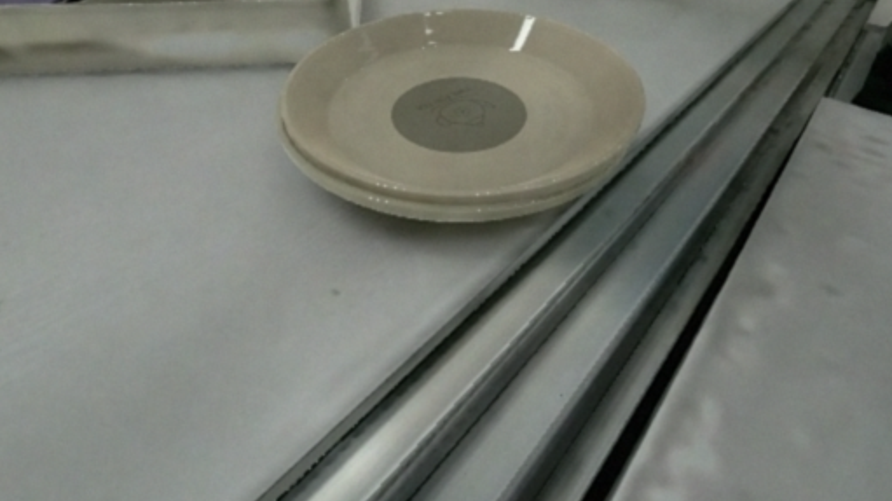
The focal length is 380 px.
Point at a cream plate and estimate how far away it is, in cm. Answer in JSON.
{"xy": [421, 124], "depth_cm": 22.8}
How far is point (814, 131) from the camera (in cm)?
24.3
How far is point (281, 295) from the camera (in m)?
0.163
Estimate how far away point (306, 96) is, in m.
0.222
